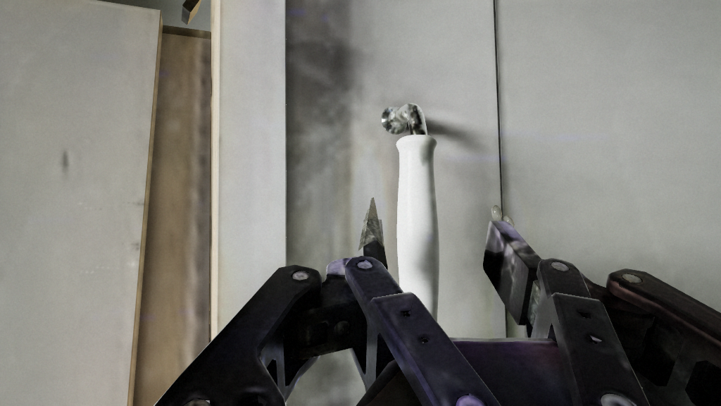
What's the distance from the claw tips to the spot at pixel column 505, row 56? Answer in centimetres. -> About 14.4 cm
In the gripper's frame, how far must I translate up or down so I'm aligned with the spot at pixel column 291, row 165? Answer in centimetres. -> Up: 1.9 cm
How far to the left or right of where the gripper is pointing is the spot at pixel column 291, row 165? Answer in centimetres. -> Left: 6.1 cm
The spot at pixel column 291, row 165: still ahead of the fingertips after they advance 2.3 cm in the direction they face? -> Yes
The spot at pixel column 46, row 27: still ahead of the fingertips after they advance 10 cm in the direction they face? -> Yes
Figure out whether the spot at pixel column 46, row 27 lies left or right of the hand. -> Left
